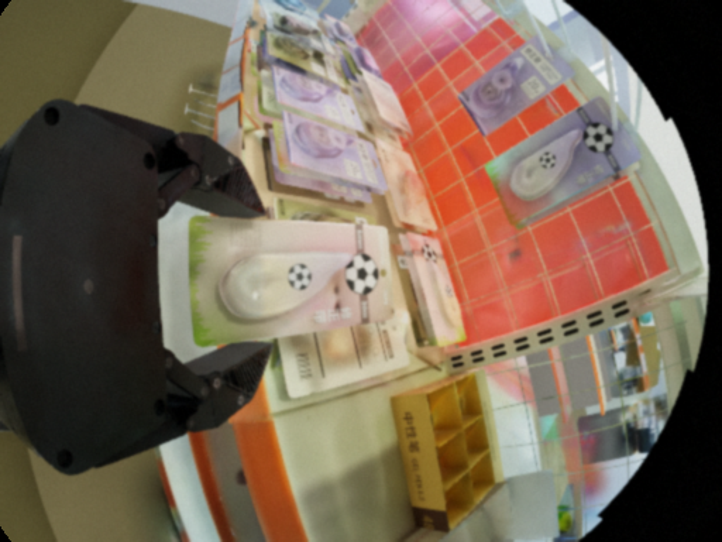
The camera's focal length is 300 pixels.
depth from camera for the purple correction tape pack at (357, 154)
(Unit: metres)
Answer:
0.378 metres.
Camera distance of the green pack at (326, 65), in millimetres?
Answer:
432 millimetres.
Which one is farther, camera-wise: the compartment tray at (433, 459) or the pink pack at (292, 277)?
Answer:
The compartment tray.
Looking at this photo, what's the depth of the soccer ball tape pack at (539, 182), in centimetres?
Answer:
25.6 centimetres.
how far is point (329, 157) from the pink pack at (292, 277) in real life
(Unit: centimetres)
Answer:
19.6 centimetres.
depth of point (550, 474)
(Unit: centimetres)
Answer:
29.9 centimetres.
